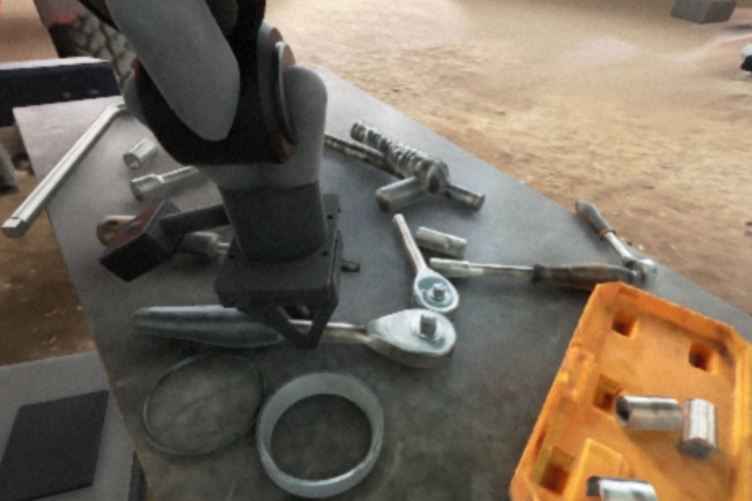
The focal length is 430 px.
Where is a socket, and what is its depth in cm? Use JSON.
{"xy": [692, 425], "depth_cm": 28.9}
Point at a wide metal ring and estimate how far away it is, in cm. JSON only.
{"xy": [318, 490], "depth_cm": 25.4}
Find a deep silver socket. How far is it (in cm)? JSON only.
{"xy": [456, 250], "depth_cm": 43.7}
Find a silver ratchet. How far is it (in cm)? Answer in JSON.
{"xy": [414, 336], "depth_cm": 34.0}
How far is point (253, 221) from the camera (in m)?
0.238
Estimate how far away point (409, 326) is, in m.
0.347
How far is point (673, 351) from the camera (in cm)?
36.3
